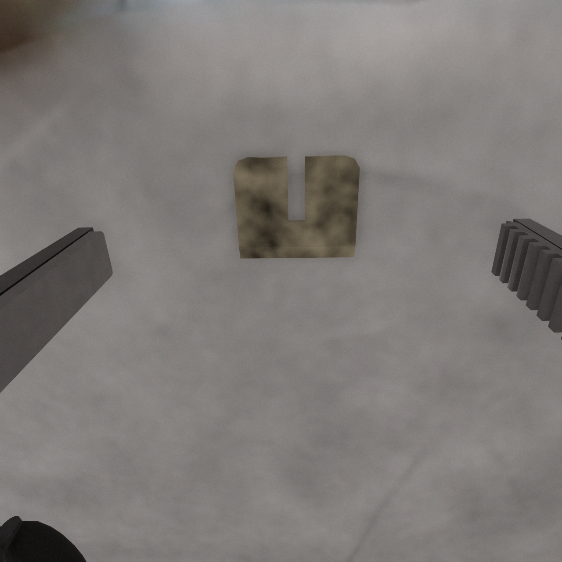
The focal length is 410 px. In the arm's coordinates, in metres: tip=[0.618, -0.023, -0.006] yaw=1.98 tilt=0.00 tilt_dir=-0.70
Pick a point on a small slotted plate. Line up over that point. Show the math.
Small slotted plate: pixel (279, 239)
Spot straight below the gripper: (298, 192)
Gap right in the picture: about -0.007 m
Gap up in the picture: about -0.018 m
Picture right, in the arm's axes = (cos(yaw), sin(yaw)) = (cos(1.98), sin(1.98)) = (-0.398, 0.917)
Picture up, in the arm's axes = (-sin(yaw), cos(yaw)) = (-0.917, -0.398)
Move = gap right * picture right + gap up * picture up = -0.007 * (-0.398, 0.917) + (-0.018) * (-0.917, -0.398) = (0.019, 0.001) m
Target = tip + move = (0.618, -0.023) + (0.019, 0.001) = (0.637, -0.022) m
Distance to move = sqrt(0.019^2 + 0.001^2) = 0.019 m
Lined up before moving (within 0.02 m)? 0.019 < 0.02, so yes
